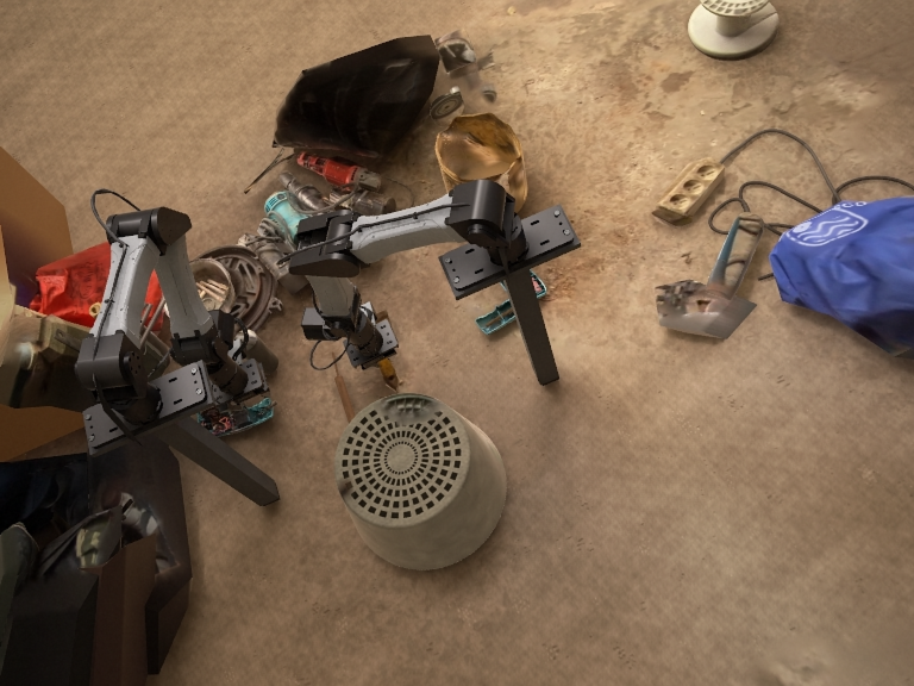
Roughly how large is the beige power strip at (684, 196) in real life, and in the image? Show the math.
Real size ≈ 17.6 cm
Opposite edges: (665, 224), (711, 158)
Apparent size = √((711 - 665)² + (224 - 158)²) = 80 px
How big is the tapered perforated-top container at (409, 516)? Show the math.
Real size ≈ 33.8 cm
Opposite edges: (381, 399), (461, 559)
Apparent size = √((461 - 381)² + (559 - 399)²) = 179 px
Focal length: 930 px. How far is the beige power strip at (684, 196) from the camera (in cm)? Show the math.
Distance = focal length · real size / apparent size = 930 · 17.6 / 80 = 204.6 cm
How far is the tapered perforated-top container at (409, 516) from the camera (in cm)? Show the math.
Distance = focal length · real size / apparent size = 930 · 33.8 / 179 = 175.6 cm
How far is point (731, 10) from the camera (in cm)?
203.0
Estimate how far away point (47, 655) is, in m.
1.543
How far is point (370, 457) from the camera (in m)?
1.683
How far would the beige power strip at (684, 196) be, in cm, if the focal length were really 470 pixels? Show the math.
Distance = focal length · real size / apparent size = 470 · 17.6 / 80 = 103.4 cm
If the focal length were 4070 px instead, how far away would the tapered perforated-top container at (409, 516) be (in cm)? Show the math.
Distance = focal length · real size / apparent size = 4070 · 33.8 / 179 = 768.5 cm
